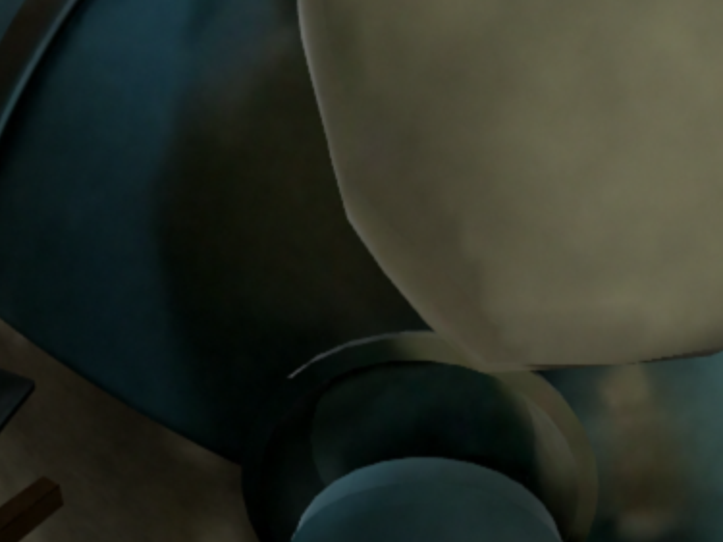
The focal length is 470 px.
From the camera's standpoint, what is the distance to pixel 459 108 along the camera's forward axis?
0.036 metres

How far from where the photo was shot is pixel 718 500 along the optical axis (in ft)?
0.329

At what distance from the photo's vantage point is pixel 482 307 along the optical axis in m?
0.043

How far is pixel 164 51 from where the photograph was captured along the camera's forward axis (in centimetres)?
11.3

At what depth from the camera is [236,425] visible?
0.396 feet

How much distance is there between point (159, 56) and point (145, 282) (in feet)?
0.202

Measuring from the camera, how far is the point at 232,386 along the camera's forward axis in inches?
4.71

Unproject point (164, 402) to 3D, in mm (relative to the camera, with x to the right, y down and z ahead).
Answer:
(-57, 37, 124)

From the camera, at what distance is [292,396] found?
8.4 cm

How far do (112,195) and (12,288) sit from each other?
0.057 meters

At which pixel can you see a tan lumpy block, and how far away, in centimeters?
[492, 135], 3.7 centimeters

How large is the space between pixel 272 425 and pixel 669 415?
0.099 meters

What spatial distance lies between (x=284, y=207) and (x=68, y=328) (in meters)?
0.082

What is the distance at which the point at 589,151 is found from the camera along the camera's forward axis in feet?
0.115

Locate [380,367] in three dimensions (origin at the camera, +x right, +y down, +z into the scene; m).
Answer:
(0.004, 0.022, 0.108)

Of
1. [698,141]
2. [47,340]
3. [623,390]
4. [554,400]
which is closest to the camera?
[698,141]

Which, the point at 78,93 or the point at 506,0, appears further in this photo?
the point at 78,93

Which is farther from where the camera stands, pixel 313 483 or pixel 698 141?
pixel 313 483
